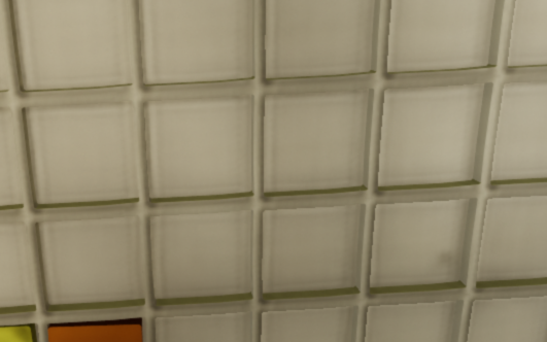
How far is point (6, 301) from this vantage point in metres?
0.121

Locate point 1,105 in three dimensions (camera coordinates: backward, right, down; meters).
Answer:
(-0.103, -0.062, -0.015)

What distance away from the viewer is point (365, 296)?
0.139 m

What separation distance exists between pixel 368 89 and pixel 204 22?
0.141ft

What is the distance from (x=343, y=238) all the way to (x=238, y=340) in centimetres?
4.1

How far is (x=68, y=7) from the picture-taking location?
0.104 m

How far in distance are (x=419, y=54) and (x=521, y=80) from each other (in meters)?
0.025

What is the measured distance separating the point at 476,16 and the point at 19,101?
0.356 feet

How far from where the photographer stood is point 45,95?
105 mm

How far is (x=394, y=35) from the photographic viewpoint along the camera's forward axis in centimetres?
12.3

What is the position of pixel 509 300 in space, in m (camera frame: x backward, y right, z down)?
(-0.154, 0.063, 0.035)

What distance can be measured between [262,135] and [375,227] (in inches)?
1.61

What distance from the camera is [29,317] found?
0.120m

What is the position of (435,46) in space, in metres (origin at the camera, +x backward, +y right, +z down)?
(-0.126, 0.037, -0.030)

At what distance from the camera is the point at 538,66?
0.427ft

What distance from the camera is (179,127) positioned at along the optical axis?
0.118 meters

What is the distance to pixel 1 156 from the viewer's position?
0.360 feet

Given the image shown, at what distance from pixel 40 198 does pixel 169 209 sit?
0.107ft
